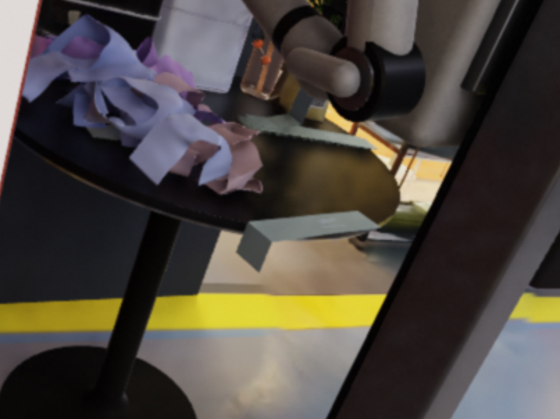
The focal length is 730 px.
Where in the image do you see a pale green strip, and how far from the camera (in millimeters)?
[299,110], 1397 millimeters

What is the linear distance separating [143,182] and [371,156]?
2.025ft

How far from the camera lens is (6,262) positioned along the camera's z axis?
173.5 centimetres

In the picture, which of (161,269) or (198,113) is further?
(161,269)

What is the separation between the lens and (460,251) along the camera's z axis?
2.666 ft

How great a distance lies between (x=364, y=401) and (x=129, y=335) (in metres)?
0.680

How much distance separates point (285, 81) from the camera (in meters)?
1.520

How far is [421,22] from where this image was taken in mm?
788

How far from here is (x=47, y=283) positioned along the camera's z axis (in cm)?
183.5

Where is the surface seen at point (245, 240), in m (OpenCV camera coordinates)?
(-0.047, 0.042, 0.982)

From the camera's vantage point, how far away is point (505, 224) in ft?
2.547

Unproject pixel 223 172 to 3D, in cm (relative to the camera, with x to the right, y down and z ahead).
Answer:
(-8.0, -5.2, 101.1)

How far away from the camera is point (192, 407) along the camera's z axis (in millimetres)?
1692

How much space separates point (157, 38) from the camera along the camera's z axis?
1373 millimetres

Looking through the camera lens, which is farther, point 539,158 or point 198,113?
point 198,113

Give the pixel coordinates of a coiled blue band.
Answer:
(170, 104)

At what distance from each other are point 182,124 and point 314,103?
2.045 feet

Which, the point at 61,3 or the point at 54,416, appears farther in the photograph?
the point at 54,416

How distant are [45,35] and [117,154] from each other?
28.6 centimetres
